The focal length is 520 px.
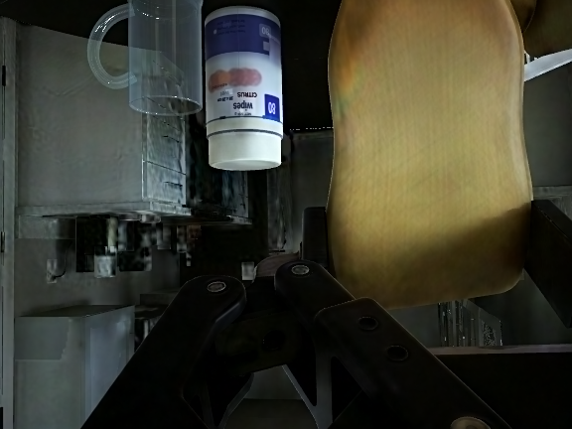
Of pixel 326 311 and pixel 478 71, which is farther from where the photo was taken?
pixel 478 71

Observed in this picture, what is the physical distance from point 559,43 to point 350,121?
11.8 cm

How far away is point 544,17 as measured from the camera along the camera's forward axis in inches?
8.20

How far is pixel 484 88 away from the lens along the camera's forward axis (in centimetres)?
14.5

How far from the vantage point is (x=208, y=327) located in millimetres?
101

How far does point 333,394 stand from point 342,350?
0.01 meters

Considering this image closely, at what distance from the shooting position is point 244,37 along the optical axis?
0.70 m

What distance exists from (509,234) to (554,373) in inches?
2.87

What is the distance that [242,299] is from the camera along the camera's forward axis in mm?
112

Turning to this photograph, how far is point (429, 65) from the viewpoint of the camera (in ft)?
0.47

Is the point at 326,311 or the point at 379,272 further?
the point at 379,272

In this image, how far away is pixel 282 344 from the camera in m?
0.12

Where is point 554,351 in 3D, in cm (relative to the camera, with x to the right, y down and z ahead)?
(4.8, 2.5, 9.2)

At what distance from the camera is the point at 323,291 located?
4.27 inches

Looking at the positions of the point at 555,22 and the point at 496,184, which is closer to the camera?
the point at 496,184

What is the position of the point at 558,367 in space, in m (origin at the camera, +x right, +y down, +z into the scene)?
(0.046, 0.026, 0.087)

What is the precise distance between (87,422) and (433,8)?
0.417 feet
